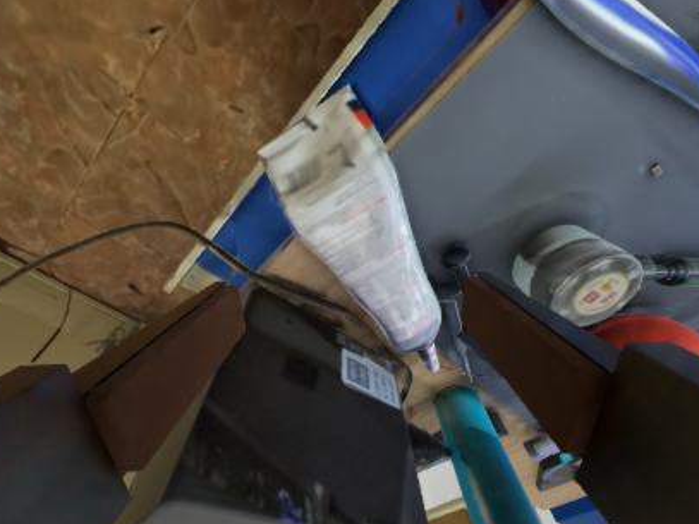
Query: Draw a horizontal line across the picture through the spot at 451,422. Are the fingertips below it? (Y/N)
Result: N.
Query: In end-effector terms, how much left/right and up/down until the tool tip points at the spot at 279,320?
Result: 45 mm left and 44 mm down in the gripper's own frame.
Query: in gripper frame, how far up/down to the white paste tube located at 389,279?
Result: The gripper's vertical error to the white paste tube located at 389,279, expressed in its own frame, is 16 mm down.
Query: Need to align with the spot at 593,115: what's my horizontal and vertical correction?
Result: Adjust 119 mm right and 65 mm up.
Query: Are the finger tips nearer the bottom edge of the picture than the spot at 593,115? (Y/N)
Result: Y.
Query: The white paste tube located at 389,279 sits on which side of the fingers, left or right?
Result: For the white paste tube located at 389,279, it's right.
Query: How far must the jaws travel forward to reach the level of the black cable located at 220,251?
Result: 101 mm from the fingertips.
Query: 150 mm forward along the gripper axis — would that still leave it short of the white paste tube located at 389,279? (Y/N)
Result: N
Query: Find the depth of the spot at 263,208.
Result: It's 238 mm away.
